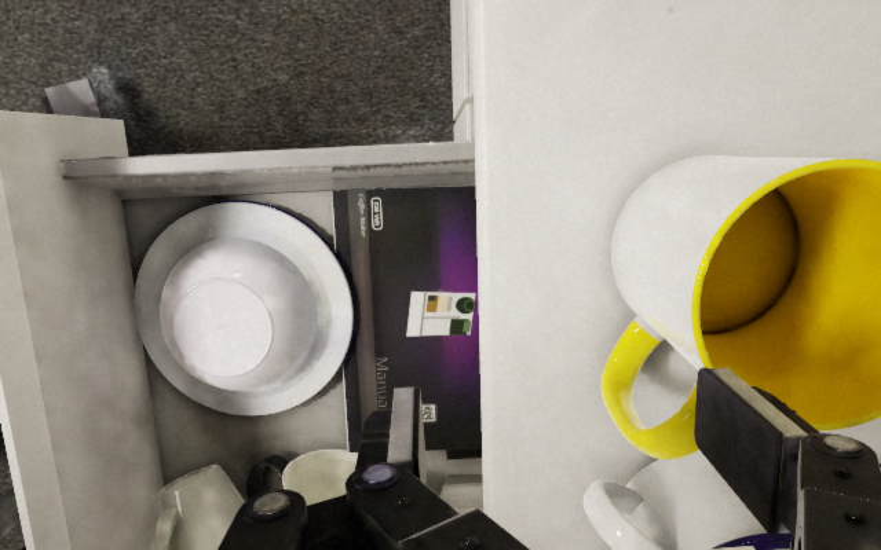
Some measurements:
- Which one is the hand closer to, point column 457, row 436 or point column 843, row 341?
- point column 843, row 341
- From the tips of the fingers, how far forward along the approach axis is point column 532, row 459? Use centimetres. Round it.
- 11 cm
